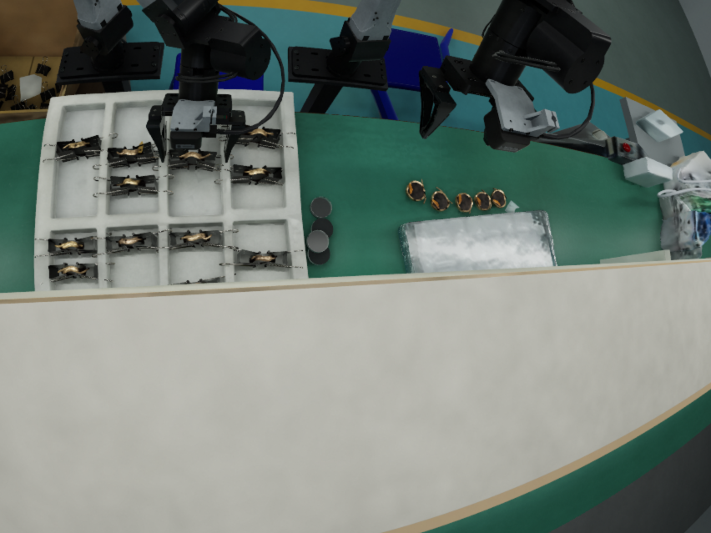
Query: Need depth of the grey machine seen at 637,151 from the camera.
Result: 107.3 cm
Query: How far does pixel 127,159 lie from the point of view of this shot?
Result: 60.2 cm
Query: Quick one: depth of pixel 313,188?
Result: 74.6 cm
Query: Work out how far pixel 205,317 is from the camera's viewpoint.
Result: 42.2 cm
